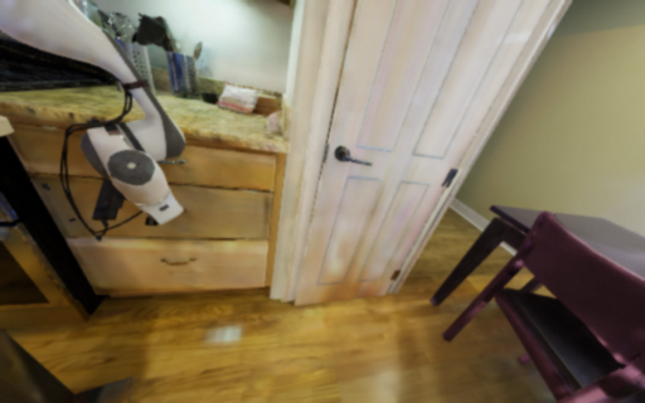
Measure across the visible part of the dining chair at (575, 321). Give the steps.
Real size: about 42.9 cm
Endpoints: (540, 372), (618, 263)
Apparent size = sqrt((618 - 540)^2 + (372 - 263)^2) = 134 px
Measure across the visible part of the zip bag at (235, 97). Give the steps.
Real size: about 16.6 cm
Endpoints: (220, 94), (256, 102)
Apparent size = sqrt((256 - 220)^2 + (102 - 94)^2) = 37 px
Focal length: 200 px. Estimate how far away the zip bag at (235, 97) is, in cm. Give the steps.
Depth = focal length * real size / apparent size = 200 * 16.6 / 37 = 89.7 cm
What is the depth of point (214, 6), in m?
0.921
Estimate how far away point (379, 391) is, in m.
0.882
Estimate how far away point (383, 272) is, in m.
1.170
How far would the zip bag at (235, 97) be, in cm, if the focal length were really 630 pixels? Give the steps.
Depth = focal length * real size / apparent size = 630 * 16.6 / 37 = 282.6 cm
